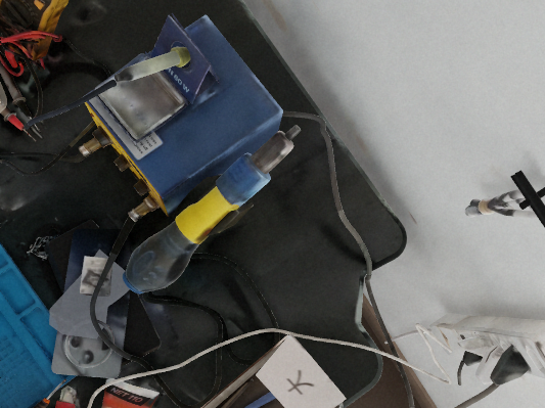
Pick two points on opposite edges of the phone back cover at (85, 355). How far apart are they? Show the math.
Real size ≈ 7.7 cm
Opposite edges: (54, 352), (121, 360)
Apparent size = √((121 − 54)² + (360 − 352)²) = 67 px
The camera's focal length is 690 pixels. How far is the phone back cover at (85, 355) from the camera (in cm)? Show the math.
Depth = focal length × real size / apparent size = 690 × 7.7 / 67 = 79.3 cm
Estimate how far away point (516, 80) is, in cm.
51.4
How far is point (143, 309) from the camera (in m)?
0.819
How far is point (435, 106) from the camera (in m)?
0.665
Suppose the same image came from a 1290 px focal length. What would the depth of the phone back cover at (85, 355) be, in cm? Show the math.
Depth = focal length × real size / apparent size = 1290 × 7.7 / 67 = 148.3 cm
